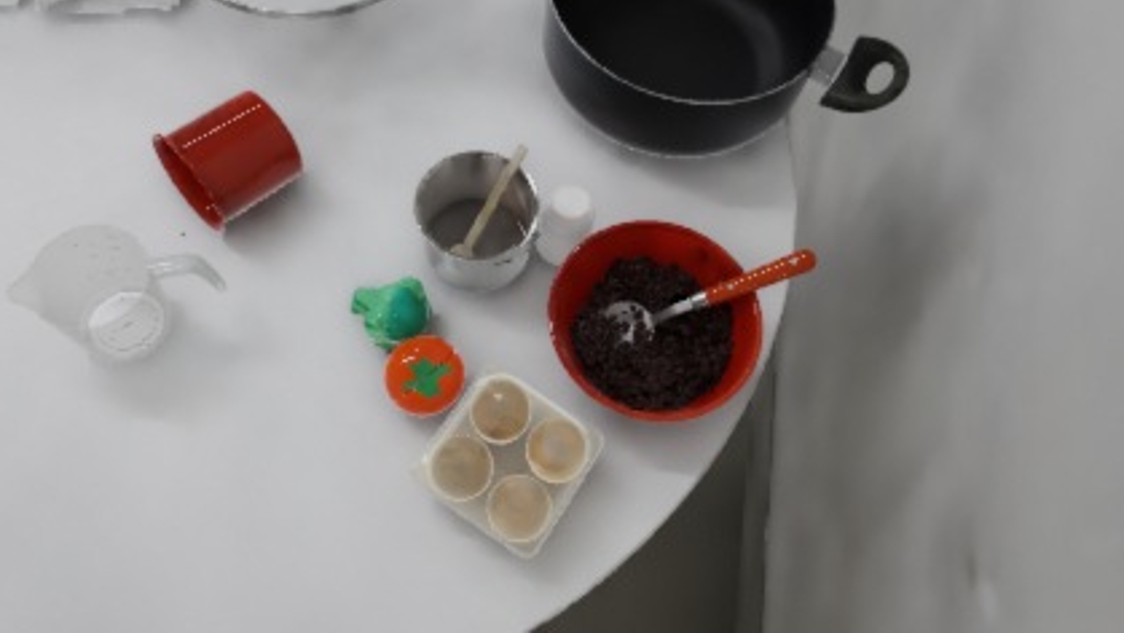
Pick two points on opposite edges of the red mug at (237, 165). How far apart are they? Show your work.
Actual span ≈ 7.7 cm
Edge pixels: (200, 115), (262, 198)
Apparent span = √((262 - 200)² + (198 - 115)²) = 104 px
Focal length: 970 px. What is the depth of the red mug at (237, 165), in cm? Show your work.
Distance = focal length · actual span / apparent span = 970 · 7.7 / 104 = 71.8 cm
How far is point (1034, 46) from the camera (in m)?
0.82
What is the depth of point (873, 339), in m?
1.08
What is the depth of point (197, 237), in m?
0.78
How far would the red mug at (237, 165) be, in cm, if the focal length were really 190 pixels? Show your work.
Distance = focal length · actual span / apparent span = 190 · 7.7 / 104 = 14.1 cm
